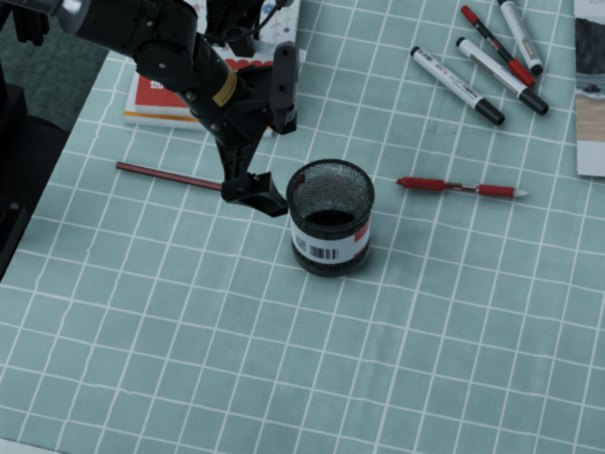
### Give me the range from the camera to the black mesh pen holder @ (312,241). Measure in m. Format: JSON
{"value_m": 2.16}

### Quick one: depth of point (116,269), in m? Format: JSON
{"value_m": 2.22}

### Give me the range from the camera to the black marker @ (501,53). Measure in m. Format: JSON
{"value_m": 2.38}

